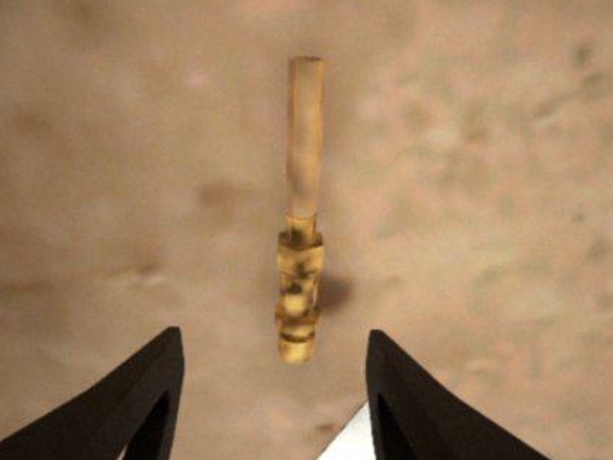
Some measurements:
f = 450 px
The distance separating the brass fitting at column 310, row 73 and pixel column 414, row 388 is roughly 8.4 centimeters.
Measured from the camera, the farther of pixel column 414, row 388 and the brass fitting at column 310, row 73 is the brass fitting at column 310, row 73.
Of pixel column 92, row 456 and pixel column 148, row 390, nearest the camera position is pixel column 92, row 456.
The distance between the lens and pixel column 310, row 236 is 14.8 centimeters.
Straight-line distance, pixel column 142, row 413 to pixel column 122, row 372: 0.9 centimeters.
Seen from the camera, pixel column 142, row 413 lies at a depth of 8.3 centimeters.
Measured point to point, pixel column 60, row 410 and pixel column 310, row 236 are 9.2 centimeters apart.
